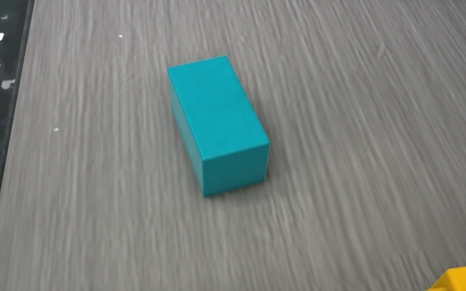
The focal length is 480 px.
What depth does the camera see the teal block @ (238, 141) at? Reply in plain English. Looks like 176 mm.
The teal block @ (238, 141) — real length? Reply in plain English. It measures roughly 55 mm.
